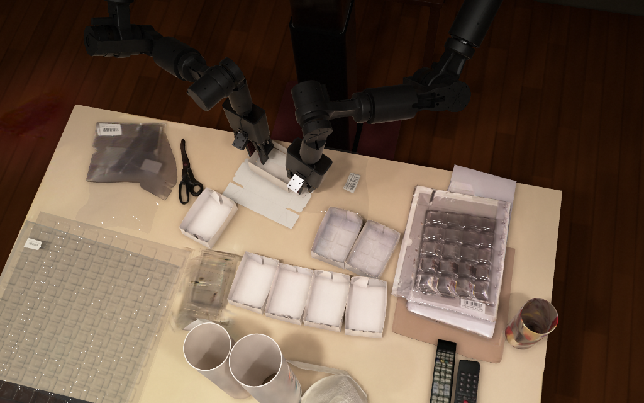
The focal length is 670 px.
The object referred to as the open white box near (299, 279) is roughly 0.4 feet long.
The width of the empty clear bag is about 0.6 feet.
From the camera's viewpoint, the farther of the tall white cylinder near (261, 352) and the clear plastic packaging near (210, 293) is the clear plastic packaging.
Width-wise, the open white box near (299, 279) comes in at 0.3 feet.
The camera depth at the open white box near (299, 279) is 5.2 feet.
